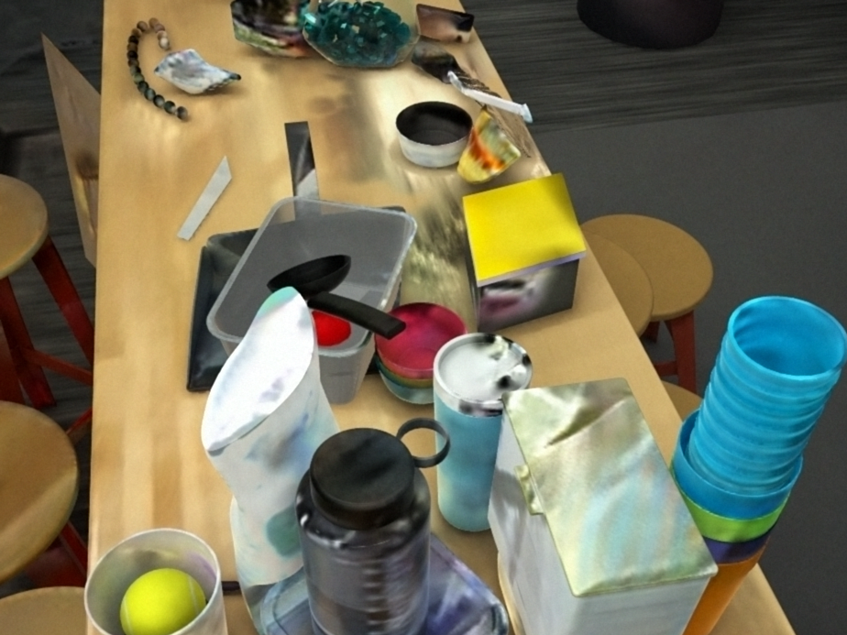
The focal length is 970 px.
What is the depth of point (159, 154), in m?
1.34
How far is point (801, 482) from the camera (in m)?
2.22
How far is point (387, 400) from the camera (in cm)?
102.8
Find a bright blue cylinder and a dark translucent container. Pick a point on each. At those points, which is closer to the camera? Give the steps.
Bright blue cylinder: pixel (757, 429), depth ≈ 62.2 cm
Dark translucent container: pixel (373, 634), depth ≈ 68.9 cm
Depths: 62.2 < 68.9
Answer: bright blue cylinder
